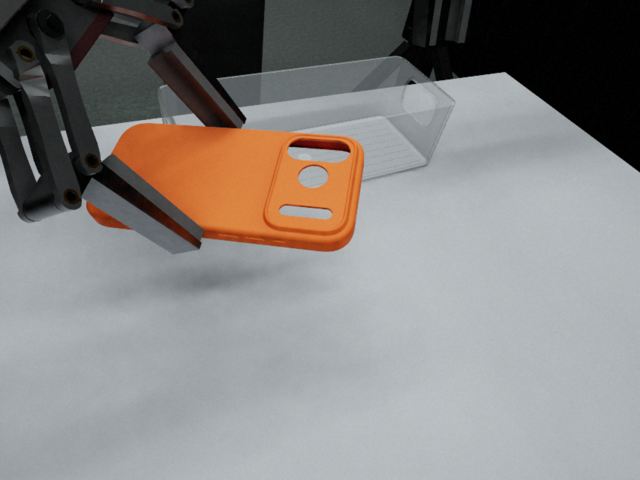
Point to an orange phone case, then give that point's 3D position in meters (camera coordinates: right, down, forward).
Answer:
(196, 169), at (-0.071, -0.041, 0.251)

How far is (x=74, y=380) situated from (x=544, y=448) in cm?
29.8

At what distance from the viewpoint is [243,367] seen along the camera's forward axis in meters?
0.291

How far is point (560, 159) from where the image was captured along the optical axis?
512 mm

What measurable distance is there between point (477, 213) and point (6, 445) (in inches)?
15.88

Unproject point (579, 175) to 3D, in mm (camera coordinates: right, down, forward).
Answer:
(282, -71, 496)

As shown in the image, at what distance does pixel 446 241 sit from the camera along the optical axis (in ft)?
1.304

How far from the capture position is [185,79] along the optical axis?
0.815 ft

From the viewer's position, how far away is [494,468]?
0.273 m

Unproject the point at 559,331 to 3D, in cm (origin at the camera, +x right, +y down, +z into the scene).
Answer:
(18.4, 7.0, 35.0)

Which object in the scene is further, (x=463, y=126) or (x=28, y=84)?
(x=463, y=126)

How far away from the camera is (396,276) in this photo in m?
0.363

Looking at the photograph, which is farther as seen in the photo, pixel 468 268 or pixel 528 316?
pixel 468 268

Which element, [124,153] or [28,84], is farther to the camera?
[124,153]

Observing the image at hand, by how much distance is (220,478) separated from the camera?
0.804ft

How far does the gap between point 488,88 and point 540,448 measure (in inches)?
18.48

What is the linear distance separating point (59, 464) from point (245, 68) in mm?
687

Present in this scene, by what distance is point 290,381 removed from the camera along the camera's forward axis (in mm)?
289
